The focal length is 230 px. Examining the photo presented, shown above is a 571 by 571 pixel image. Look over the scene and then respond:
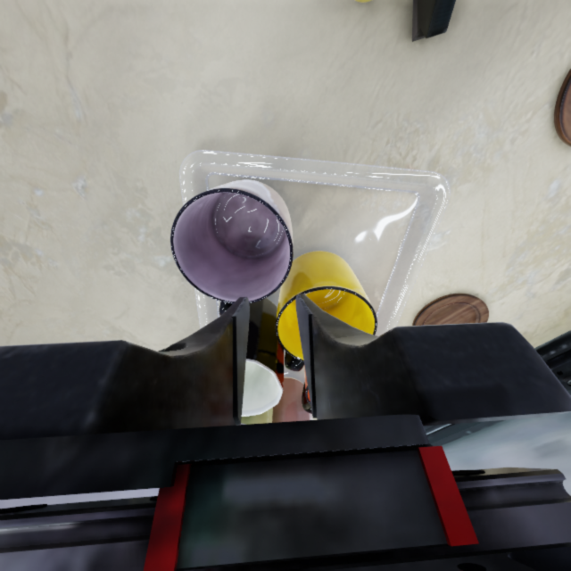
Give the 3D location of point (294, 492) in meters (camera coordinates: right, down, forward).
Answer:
(0.001, 0.022, 0.024)

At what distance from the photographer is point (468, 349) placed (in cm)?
3.3

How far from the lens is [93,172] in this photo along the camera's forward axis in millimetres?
226

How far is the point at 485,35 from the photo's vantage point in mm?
170

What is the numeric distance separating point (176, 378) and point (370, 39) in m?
0.255

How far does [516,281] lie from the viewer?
0.892 feet

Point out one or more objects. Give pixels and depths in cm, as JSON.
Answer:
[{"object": "light purple cup", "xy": [252, 255], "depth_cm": 25.5}]

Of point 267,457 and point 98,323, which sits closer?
point 267,457

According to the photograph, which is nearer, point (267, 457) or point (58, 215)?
point (267, 457)

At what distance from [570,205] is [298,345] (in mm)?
303

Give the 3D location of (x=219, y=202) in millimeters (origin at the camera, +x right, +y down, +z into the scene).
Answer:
(-65, -81, 227)

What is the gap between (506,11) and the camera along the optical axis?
0.537ft

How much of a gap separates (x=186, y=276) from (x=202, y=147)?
124mm

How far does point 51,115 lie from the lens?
20.4 cm

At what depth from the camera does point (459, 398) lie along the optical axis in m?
0.029

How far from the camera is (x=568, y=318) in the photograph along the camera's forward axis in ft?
0.973

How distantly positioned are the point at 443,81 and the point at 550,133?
0.356 feet

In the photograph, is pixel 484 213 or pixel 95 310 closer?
pixel 484 213
